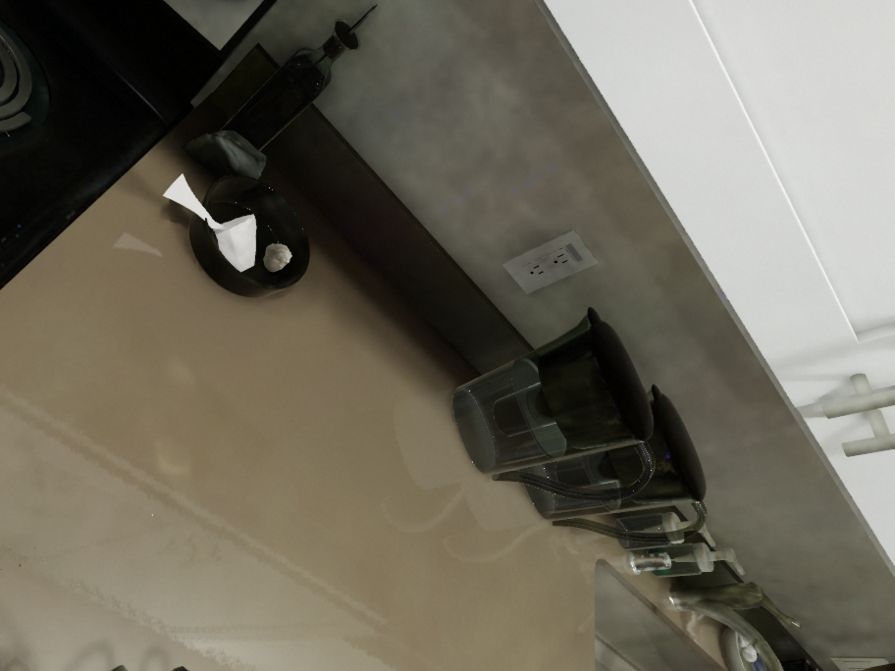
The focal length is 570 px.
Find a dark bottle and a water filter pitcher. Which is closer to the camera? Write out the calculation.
Dark bottle: at (309, 80), depth: about 62.4 cm
Water filter pitcher: at (590, 406), depth: about 74.0 cm
Compare the depths: 62.4 < 74.0
Answer: dark bottle
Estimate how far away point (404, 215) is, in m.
0.792
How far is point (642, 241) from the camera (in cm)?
74.5
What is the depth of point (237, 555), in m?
0.547
